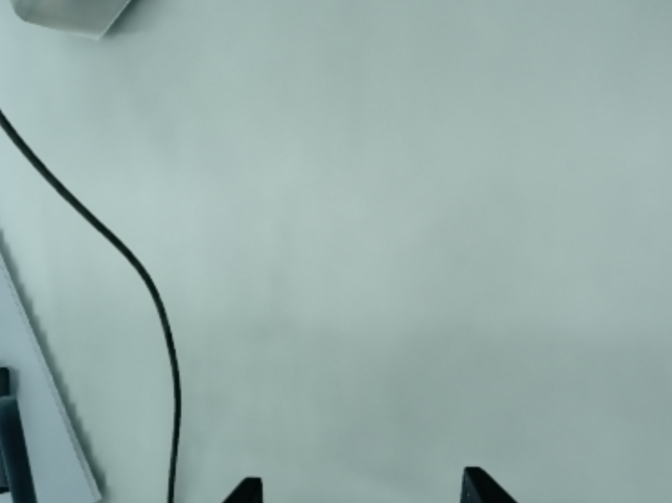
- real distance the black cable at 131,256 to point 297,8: 15.6 cm
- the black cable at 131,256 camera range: 30.4 cm
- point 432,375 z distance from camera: 29.7 cm
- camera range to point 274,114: 33.9 cm
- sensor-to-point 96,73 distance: 42.0 cm
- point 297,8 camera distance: 32.5 cm
